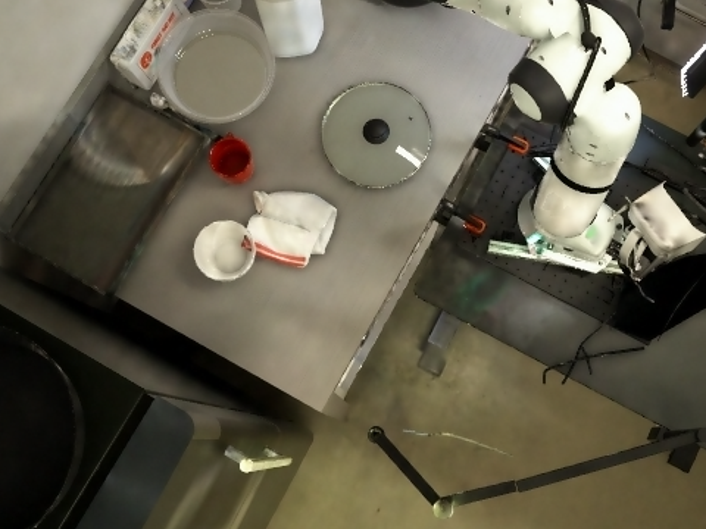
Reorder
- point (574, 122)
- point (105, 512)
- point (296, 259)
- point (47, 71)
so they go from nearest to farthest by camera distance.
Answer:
point (105, 512) → point (574, 122) → point (47, 71) → point (296, 259)

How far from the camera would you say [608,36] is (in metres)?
1.329

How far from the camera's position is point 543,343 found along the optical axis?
1.987m

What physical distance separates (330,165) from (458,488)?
1229 mm

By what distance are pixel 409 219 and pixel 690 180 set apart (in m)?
0.618

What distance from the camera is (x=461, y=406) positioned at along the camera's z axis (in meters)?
2.919

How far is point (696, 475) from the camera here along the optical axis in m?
2.853

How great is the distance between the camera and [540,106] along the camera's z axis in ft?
4.386

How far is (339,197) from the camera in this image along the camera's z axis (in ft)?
6.921

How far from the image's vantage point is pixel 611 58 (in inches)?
52.62

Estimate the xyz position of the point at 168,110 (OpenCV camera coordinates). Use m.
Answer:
(-0.416, -0.348, 2.161)

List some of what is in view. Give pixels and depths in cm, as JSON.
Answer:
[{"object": "gray tray", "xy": [90, 200], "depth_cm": 212.4}, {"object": "white boxy block", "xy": [672, 241], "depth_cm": 182.7}, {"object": "white paper towel roll", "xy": [291, 21], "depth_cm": 198.8}]

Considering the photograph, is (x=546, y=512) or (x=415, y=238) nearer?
(x=415, y=238)

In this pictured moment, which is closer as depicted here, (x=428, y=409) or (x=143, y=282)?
(x=143, y=282)

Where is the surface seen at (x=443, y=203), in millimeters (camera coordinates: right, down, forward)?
(192, -129, 2005)

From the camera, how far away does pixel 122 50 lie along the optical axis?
80.76 inches

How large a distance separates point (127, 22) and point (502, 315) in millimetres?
1035

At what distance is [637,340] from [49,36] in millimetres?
1339
